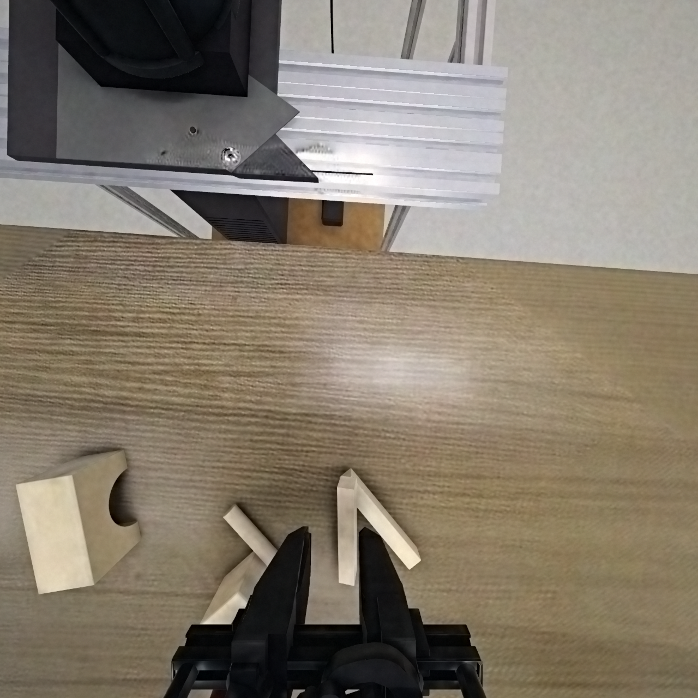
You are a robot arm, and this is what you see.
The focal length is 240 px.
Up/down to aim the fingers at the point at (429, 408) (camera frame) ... up
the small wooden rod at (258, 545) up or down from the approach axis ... down
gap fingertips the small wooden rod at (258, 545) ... 0.057 meters
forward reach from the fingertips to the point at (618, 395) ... 0.033 meters
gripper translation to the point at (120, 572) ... 0.143 meters to the left, 0.044 meters down, 0.031 meters forward
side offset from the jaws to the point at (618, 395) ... 0.185 meters to the right
